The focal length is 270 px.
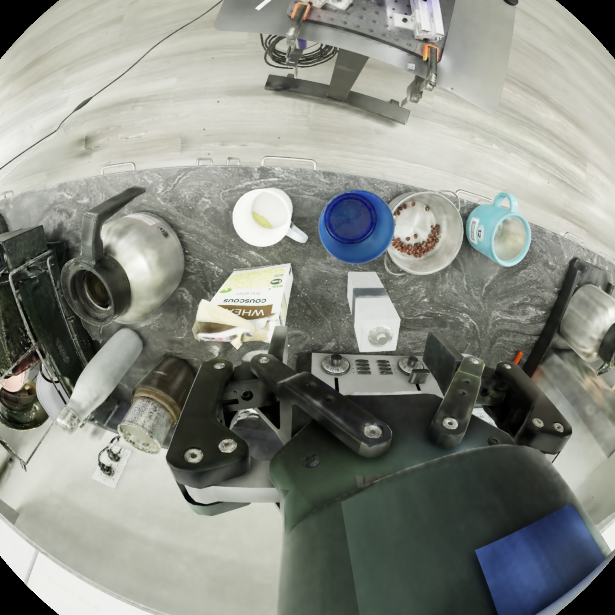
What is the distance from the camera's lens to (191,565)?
0.32 metres

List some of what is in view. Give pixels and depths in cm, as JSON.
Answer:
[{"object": "silver metal pot", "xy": [424, 220], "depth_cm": 38.4}, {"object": "blue plastic cup", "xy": [364, 229], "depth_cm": 33.8}, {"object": "black dish rack", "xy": [55, 324], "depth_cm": 38.8}, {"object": "silver coffee pot", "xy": [152, 252], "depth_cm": 33.1}, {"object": "bottle", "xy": [117, 362], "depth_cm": 42.2}]

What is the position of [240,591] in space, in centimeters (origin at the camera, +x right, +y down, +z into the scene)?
(-12.2, 52.1, 29.2)

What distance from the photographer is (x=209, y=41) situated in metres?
0.78

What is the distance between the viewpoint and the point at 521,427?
0.257ft

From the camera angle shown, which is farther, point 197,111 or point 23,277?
point 197,111

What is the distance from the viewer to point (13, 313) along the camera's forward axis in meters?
0.28

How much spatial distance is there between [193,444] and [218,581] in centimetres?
54.5

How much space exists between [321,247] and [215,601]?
0.67m

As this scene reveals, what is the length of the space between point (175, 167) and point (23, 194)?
451 millimetres

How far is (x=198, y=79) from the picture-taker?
88.3cm

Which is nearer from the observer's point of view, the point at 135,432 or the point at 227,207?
the point at 227,207

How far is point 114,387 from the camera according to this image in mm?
409

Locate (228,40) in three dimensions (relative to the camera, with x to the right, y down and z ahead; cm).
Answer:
(-36.3, -123.3, 78.8)

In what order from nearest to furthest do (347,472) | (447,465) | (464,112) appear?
(447,465)
(347,472)
(464,112)

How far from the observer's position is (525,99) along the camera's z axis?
81.2 centimetres

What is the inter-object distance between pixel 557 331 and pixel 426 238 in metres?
0.45

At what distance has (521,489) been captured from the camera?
0.03m
